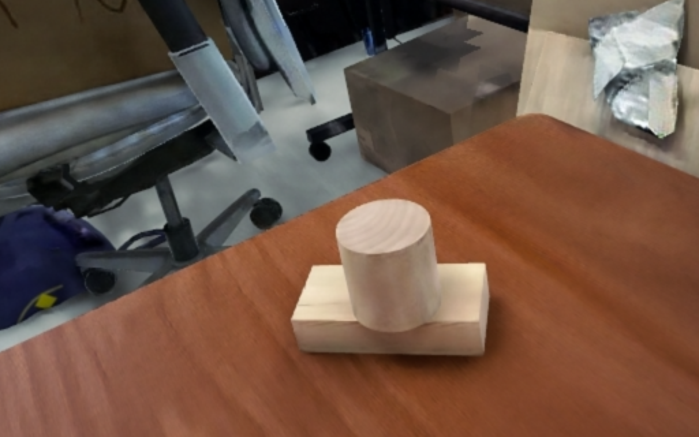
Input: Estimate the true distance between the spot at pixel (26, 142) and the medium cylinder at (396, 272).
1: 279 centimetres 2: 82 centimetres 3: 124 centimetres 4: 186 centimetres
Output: 2: 82 centimetres
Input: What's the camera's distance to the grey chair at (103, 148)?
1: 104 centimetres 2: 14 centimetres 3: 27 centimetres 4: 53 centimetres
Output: 1: 104 centimetres
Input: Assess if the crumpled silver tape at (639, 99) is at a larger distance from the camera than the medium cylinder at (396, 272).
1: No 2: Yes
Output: 2: Yes
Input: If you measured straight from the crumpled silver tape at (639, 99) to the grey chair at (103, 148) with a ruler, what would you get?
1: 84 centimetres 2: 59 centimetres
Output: 1: 84 centimetres
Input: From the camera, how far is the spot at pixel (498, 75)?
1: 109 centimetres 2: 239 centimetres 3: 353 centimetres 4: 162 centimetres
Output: 4: 162 centimetres
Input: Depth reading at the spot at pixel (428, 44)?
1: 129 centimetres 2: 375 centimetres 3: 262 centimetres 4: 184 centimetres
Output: 4: 184 centimetres
